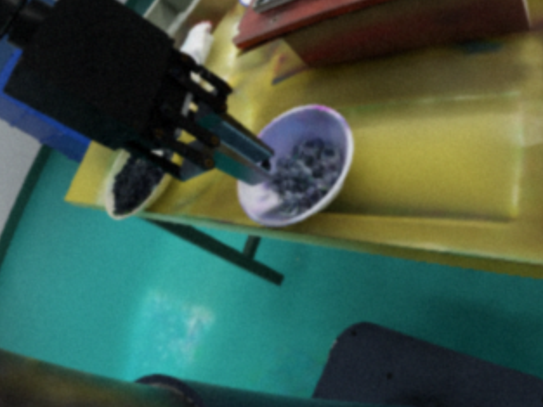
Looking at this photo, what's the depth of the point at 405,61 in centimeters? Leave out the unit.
39.7
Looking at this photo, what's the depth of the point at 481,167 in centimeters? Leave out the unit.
29.8
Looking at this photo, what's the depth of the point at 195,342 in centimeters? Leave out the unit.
145.0
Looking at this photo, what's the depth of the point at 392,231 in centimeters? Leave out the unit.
32.7
